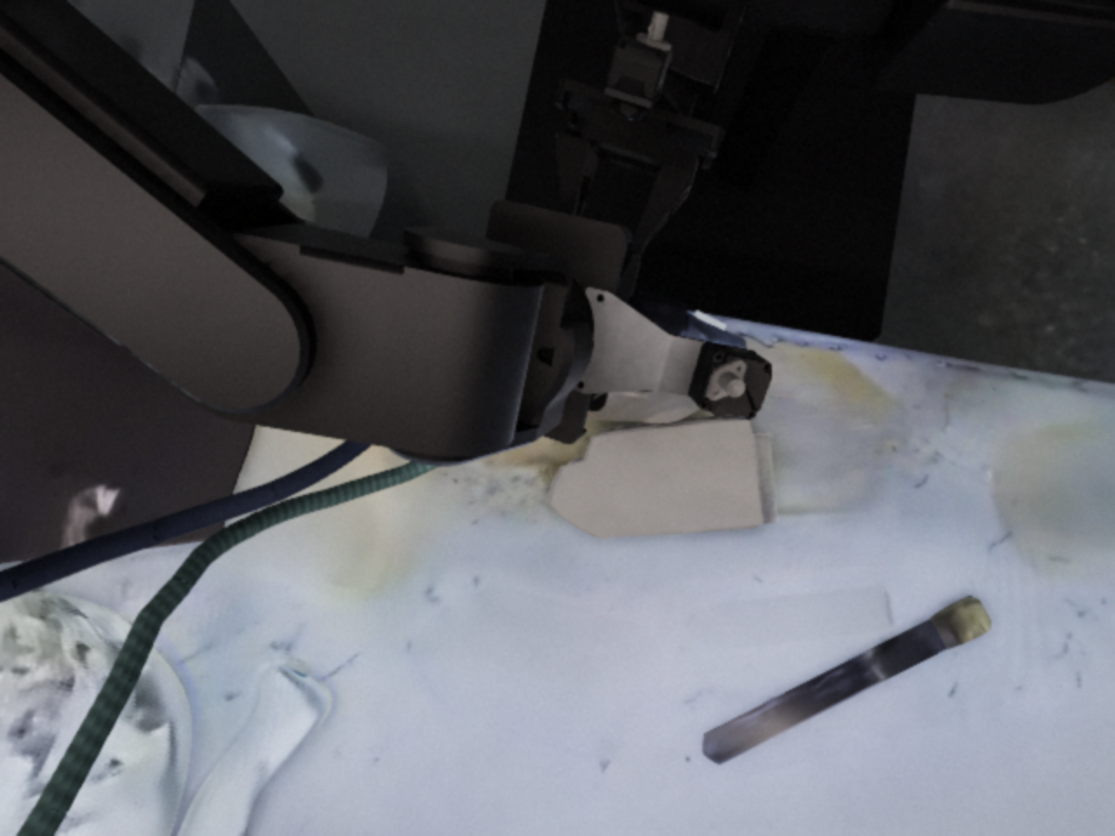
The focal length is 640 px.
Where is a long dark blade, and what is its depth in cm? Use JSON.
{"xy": [898, 657], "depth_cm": 45.1}
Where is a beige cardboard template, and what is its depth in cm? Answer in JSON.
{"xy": [641, 469], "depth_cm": 46.9}
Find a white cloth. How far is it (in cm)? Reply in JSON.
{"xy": [253, 755], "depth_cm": 44.8}
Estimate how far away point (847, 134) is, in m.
1.00
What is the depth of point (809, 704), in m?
0.45
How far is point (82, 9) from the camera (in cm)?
86.7
